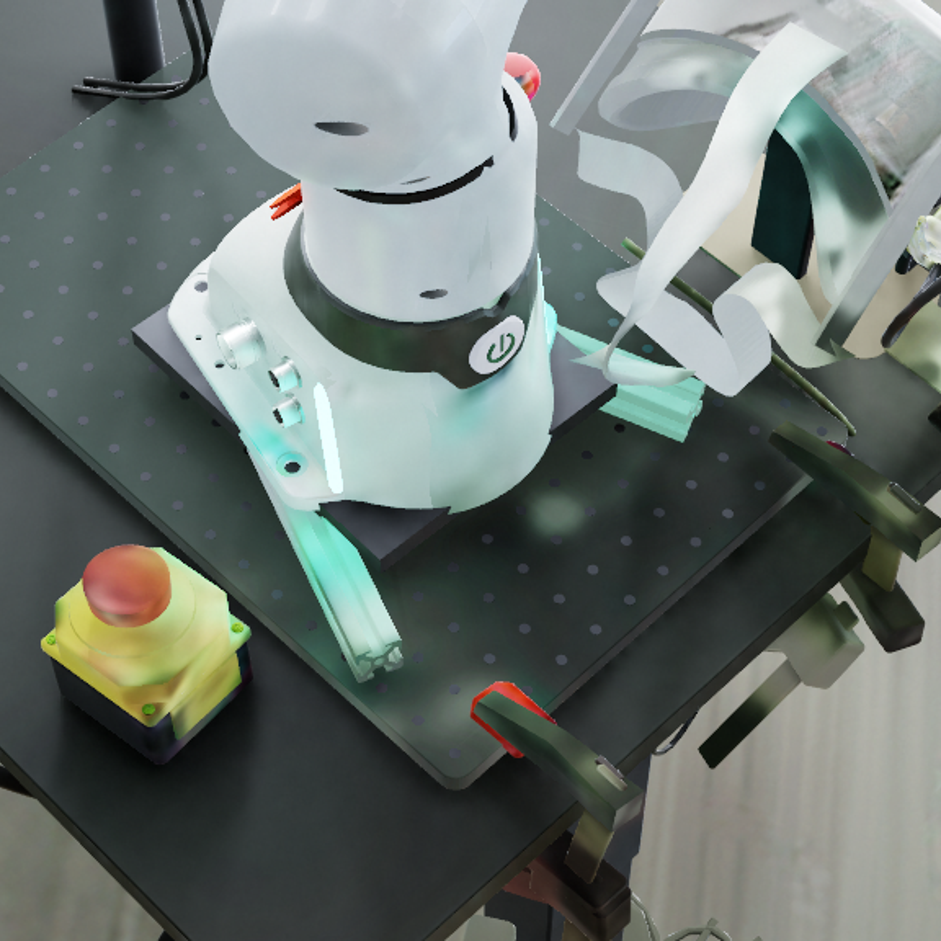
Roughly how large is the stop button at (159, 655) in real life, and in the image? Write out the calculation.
True span ≈ 10.2 cm
Opposite edges: (70, 589), (226, 705)
Span in pixels = √((226 - 70)² + (705 - 589)²) = 194 px
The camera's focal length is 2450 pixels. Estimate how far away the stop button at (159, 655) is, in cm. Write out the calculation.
Depth = focal length × true span / span in pixels = 2450 × 10.2 / 194 = 128.8 cm
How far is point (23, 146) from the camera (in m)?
1.465
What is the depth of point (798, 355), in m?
1.236
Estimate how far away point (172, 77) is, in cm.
147.2
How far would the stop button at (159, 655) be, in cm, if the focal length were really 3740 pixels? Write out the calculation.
Depth = focal length × true span / span in pixels = 3740 × 10.2 / 194 = 196.6 cm
